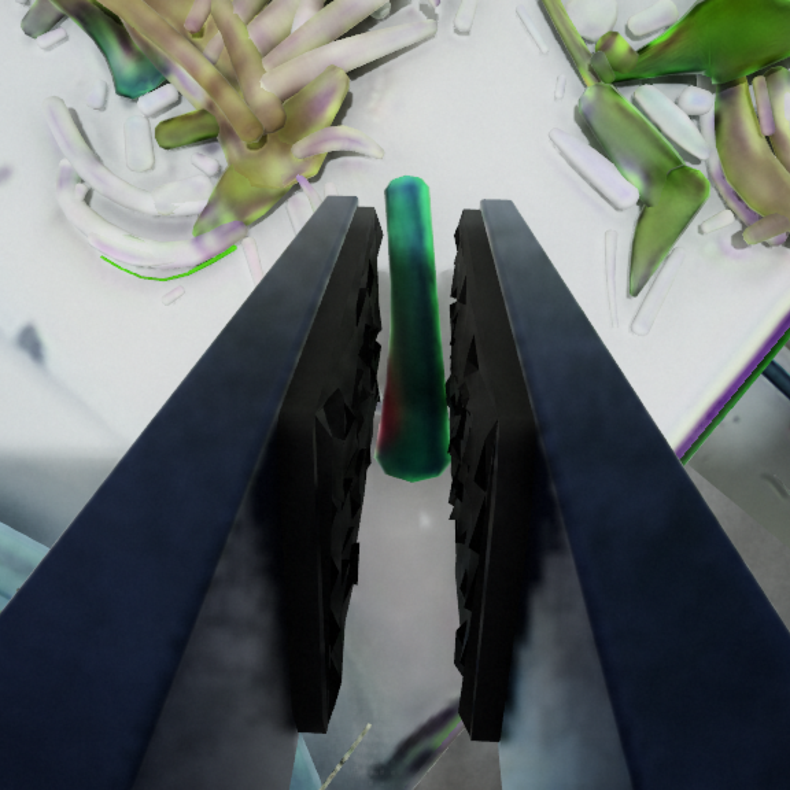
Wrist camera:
The gripper is lined up with the brownish plant scraps at (265, 80) once it moves 0.028 m to the left and 0.021 m up.
Counting only the direction the gripper points, the brownish plant scraps at (265, 80) is ahead of the jaw tips by 0.057 m.
